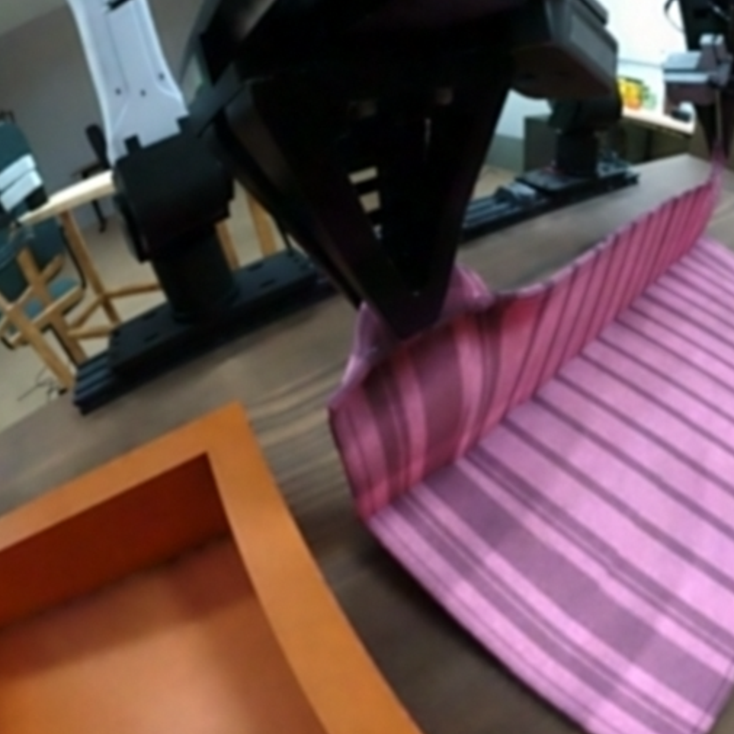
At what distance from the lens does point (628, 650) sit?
123 millimetres

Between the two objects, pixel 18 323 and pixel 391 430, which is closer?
pixel 391 430

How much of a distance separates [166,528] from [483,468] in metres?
0.166

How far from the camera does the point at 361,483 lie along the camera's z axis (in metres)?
0.152

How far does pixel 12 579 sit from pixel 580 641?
0.939 feet

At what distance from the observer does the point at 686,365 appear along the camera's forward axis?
0.761 ft

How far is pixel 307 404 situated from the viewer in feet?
0.903

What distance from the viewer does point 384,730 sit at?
83 millimetres

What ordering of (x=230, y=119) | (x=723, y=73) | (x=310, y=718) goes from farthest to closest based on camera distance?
(x=723, y=73) > (x=310, y=718) > (x=230, y=119)

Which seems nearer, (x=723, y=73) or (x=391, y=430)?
(x=391, y=430)

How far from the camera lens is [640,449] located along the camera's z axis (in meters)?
0.195

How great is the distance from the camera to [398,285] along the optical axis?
105 mm

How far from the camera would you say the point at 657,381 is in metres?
0.228

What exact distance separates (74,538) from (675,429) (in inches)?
13.23

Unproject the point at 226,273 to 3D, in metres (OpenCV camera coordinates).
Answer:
(-0.116, -0.075, 0.319)

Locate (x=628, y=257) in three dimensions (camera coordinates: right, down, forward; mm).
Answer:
(169, -70, 223)

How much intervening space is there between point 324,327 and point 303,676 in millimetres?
270

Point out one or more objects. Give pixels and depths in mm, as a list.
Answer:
- hand towel (595, 419): 217 mm
